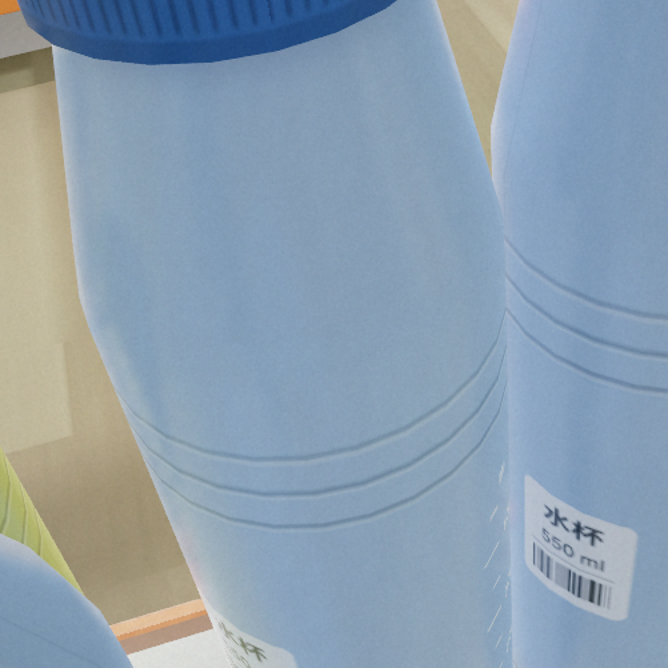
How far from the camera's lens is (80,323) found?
4.301ft

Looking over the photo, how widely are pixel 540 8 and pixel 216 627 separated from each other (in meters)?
0.131

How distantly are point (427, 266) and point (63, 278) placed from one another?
51.33 inches

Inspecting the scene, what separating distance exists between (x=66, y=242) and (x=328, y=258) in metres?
1.369

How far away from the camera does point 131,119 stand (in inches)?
4.71

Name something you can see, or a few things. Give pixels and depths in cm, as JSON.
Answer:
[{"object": "light blue bottle", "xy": [295, 428], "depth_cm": 14.0}]

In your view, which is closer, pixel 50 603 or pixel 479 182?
pixel 50 603

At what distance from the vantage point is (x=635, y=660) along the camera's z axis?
0.226 m

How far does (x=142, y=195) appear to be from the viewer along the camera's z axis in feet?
0.409

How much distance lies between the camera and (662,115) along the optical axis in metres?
0.137

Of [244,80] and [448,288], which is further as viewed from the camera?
[448,288]

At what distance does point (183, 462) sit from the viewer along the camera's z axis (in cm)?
15.4

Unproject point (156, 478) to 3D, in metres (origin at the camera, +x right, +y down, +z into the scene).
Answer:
(-0.029, 0.024, 0.170)

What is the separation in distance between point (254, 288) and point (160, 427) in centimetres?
3.3

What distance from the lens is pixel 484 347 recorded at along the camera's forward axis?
152mm

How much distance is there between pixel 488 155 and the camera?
1.458 m

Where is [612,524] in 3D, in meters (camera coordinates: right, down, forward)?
(0.054, 0.037, 0.195)

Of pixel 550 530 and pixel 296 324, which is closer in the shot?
pixel 296 324
